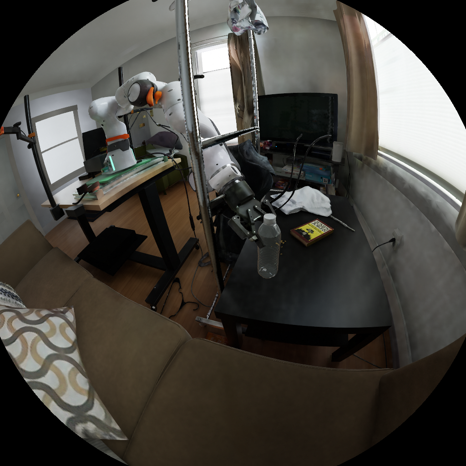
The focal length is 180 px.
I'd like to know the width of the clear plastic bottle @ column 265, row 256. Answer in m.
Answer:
0.059 metres
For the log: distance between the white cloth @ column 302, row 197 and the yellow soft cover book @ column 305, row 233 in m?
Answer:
0.278 metres
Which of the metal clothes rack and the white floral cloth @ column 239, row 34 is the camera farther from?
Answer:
The white floral cloth
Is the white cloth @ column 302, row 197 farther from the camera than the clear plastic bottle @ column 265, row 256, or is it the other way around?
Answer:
The white cloth
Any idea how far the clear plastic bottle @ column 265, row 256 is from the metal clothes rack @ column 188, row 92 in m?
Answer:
0.411 metres
